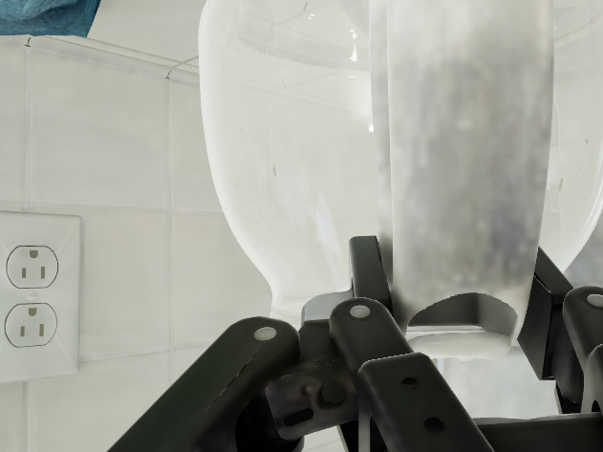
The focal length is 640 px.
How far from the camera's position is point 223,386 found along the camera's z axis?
0.104 meters

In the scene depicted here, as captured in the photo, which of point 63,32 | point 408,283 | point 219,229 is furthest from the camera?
point 219,229

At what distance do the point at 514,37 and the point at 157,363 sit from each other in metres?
0.458

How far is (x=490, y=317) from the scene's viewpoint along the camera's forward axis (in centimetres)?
16.2

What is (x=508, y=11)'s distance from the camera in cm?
10.7

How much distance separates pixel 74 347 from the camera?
468 mm

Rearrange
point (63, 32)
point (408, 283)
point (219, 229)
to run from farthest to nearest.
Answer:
point (219, 229), point (63, 32), point (408, 283)

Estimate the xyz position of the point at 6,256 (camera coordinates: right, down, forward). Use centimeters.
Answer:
(-19.5, 2.0, 44.0)

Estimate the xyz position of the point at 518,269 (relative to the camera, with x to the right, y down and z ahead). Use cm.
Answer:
(4.3, 0.9, 12.4)

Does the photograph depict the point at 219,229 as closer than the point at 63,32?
No

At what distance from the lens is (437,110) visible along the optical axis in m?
0.112

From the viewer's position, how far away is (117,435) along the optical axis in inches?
19.26

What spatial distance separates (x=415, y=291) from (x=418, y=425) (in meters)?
0.047

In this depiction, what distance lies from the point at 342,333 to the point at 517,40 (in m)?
0.060

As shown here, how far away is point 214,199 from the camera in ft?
1.864

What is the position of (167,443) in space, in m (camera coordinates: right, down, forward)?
(-0.019, 0.031, 0.092)

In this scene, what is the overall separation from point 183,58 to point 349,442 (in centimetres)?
43.8

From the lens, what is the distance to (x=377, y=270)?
14.5 centimetres

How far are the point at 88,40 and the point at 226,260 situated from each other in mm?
211

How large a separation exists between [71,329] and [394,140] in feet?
1.312

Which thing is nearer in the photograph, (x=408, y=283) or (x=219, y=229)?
(x=408, y=283)

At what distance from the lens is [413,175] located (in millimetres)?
119
